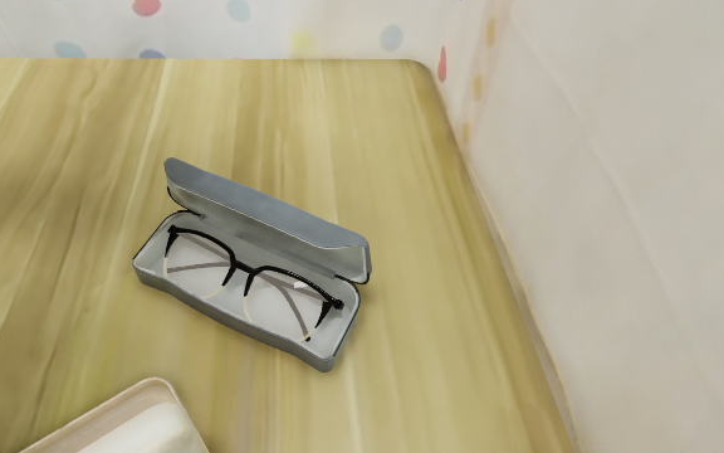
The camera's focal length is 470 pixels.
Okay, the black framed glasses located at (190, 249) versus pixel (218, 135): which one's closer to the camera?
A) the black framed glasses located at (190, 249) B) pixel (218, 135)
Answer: A
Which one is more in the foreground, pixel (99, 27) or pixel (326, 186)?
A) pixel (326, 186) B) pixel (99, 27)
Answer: A
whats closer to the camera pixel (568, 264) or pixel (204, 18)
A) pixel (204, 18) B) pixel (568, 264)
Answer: B
